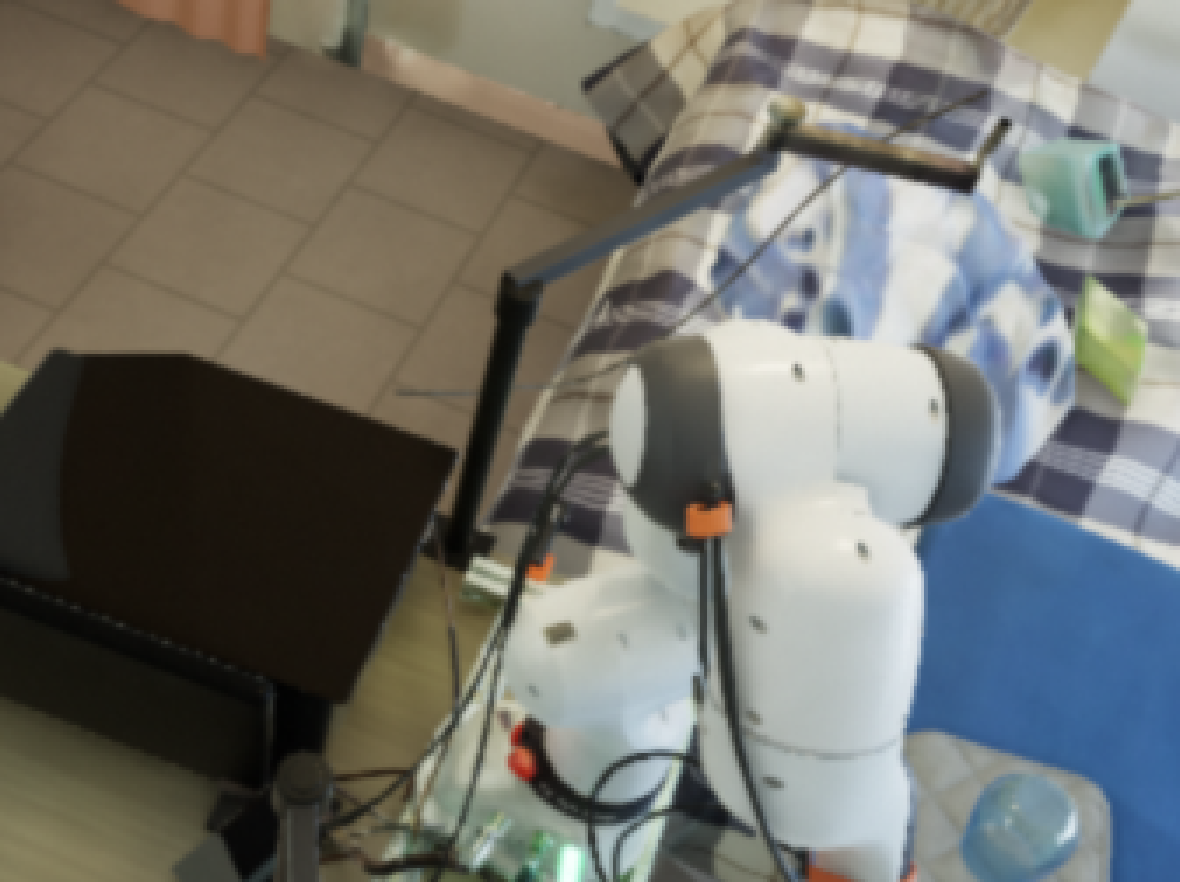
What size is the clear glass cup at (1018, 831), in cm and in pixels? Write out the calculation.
True size ≈ 11.7 cm
Endpoints: (973, 876), (1062, 788)
Size in the image = sqrt((1062 - 973)^2 + (876 - 788)^2) = 125 px
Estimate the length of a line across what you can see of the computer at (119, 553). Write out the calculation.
True size ≈ 37.3 cm
Endpoints: (56, 717), (197, 357)
Size in the image = sqrt((197 - 56)^2 + (717 - 357)^2) = 387 px
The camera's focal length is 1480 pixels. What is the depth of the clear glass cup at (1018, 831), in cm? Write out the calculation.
Distance from the camera = focal length * true size / size in the image = 1480 * 11.7 / 125 = 138.5 cm
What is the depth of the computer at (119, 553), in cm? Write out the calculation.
Distance from the camera = focal length * true size / size in the image = 1480 * 37.3 / 387 = 142.6 cm
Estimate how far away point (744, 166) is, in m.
1.416
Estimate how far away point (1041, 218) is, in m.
2.250
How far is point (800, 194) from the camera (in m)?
2.124
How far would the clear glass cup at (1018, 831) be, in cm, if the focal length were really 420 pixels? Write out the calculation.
Distance from the camera = focal length * true size / size in the image = 420 * 11.7 / 125 = 39.3 cm
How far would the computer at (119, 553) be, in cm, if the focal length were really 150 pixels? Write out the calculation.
Distance from the camera = focal length * true size / size in the image = 150 * 37.3 / 387 = 14.5 cm
